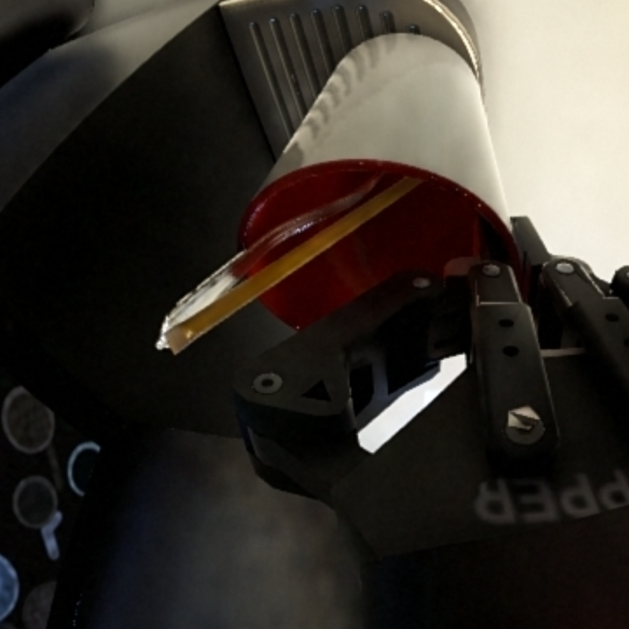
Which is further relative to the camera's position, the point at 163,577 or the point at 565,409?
the point at 163,577

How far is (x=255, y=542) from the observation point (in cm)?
12.7

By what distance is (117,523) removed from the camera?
0.468 feet

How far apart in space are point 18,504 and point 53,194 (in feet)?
0.286

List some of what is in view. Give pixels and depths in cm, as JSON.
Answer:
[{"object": "light brown stick", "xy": [357, 217], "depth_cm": 16.4}, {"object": "metal spoon", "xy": [200, 294], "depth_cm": 13.9}]

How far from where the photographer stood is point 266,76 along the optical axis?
22.1cm

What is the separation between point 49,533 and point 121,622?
1.25 inches

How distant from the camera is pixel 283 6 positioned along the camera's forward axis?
0.618ft

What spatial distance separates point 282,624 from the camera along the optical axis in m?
0.111

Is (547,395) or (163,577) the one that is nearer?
(547,395)

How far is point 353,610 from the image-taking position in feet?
0.367

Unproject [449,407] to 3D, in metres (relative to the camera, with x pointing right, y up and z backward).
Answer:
(0.023, -0.017, -0.085)

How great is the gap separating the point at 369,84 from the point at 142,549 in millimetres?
167

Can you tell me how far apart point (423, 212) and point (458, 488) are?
0.167m

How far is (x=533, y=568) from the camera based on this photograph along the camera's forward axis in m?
0.038

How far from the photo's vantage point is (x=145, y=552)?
0.439 feet

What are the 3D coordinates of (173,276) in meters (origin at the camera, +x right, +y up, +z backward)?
(-0.055, 0.012, -0.187)

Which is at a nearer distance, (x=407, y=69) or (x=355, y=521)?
(x=355, y=521)
